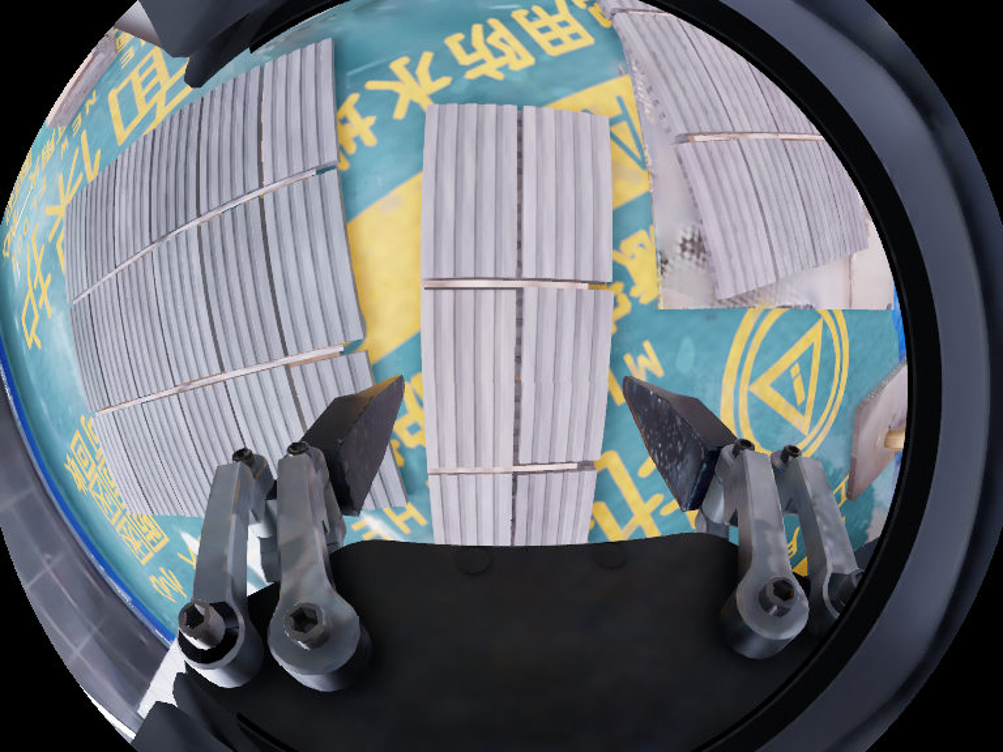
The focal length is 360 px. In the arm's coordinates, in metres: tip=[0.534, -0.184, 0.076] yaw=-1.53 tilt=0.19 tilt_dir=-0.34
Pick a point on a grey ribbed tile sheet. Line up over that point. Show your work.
Grey ribbed tile sheet: at (143, 256)
Where the gripper would land: (503, 356)
Gap right in the image ≈ -0.253 m
Gap up in the image ≈ 0.075 m
Image right, in the arm's axes = (cos(yaw), sin(yaw)) = (cos(-1.53), sin(-1.53)) = (0.041, -0.999)
Image up, in the arm's axes = (-sin(yaw), cos(yaw)) = (0.999, 0.041)
Move = gap right · image right + gap up · image up = -0.253 · (0.041, -0.999) + 0.075 · (0.999, 0.041) = (0.065, 0.256) m
Target = tip + move = (0.534, -0.184) + (0.065, 0.256) = (0.599, 0.072) m
Distance to move = √(0.065² + 0.256²) = 0.264 m
Lined up before the move (within 0.02 m)? 0.264 ≥ 0.02, so no
